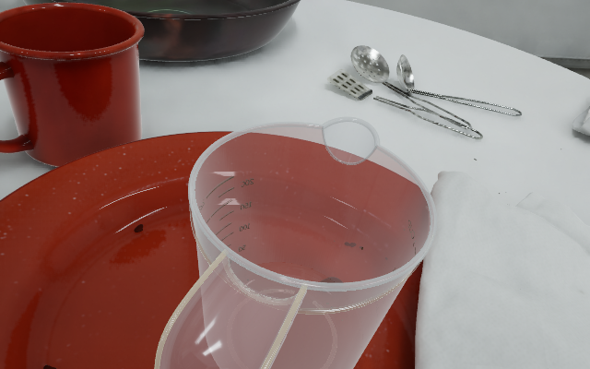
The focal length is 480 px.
**From where this photo was taken, how far away is the steel skimmer @ column 375, row 56?
a. 39.1 in b. 19.8 in c. 77.3 in**
b

**Based on this photo, what's the distance between the small steel ladle @ column 404, row 71 and the steel skimmer @ column 375, row 56?
a. 3.1 in b. 1.5 in**
b

**Range to the point at column 94, row 173?
a. 18.5 in b. 10.4 in**
b

**Could you estimate how much farther the point at column 397, row 21 is from the camera than the point at column 5, row 17?
a. 14.2 in b. 3.9 in c. 27.1 in d. 7.5 in**
a

